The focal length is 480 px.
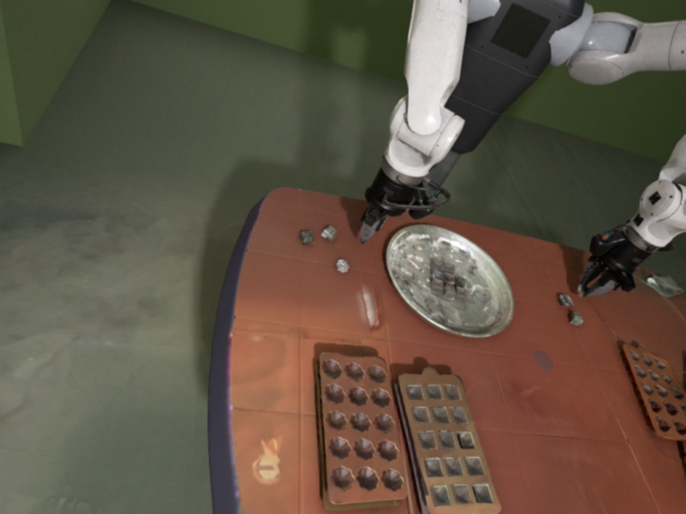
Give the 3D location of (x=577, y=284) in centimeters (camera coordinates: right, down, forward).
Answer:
(56.4, 6.7, 114.6)

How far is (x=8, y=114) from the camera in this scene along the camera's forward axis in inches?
69.01

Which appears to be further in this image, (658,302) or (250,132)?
(250,132)

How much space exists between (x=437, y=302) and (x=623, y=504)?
0.446 meters

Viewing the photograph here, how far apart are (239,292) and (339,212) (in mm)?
322

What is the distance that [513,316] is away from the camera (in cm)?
99.0

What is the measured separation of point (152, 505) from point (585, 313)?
116.6cm

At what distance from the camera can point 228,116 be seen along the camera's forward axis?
2454mm

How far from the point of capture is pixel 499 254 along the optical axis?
1119 mm

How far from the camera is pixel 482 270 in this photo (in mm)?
1055

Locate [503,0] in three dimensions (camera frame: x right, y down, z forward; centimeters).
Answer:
(32.2, -51.6, 95.7)

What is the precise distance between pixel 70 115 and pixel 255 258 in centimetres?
170.1

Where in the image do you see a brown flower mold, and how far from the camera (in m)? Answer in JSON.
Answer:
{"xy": [376, 475], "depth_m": 0.631}

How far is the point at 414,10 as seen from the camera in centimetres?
71.0

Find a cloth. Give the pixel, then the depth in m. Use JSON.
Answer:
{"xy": [667, 287], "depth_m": 1.252}

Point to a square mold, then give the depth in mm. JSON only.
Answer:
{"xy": [448, 492], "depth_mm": 649}

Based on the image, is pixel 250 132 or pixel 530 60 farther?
pixel 250 132

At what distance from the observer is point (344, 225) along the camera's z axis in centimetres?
99.8

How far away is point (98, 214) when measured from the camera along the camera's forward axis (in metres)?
1.766

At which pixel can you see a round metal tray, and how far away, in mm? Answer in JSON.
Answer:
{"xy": [485, 278], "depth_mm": 1038}

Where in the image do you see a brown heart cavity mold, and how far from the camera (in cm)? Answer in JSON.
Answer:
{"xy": [648, 375], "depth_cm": 98.1}
